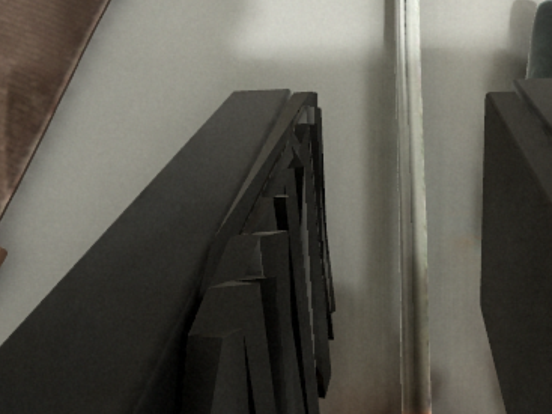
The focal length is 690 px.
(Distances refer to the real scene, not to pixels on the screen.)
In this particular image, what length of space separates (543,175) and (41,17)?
0.295 ft

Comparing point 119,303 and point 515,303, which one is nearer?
point 119,303

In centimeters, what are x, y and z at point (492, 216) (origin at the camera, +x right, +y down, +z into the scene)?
(2.2, 0.1, 7.0)

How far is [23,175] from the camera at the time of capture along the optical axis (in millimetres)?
108

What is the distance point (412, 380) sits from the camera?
3.49 inches

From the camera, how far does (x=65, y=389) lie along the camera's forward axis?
0.030 metres

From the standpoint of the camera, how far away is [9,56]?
11.3 cm

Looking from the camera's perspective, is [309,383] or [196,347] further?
[309,383]

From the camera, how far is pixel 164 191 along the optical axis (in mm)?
51

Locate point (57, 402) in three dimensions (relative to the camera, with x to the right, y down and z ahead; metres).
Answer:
(-0.009, 0.008, 0.029)

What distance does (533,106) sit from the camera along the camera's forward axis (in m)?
0.063

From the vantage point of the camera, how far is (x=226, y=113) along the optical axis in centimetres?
6.9

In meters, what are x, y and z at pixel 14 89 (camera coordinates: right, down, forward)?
(-0.040, -0.018, 0.111)

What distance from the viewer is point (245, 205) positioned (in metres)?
0.047

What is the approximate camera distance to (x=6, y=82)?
0.366ft

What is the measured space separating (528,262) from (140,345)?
3.2 centimetres

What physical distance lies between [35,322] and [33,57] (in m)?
0.086
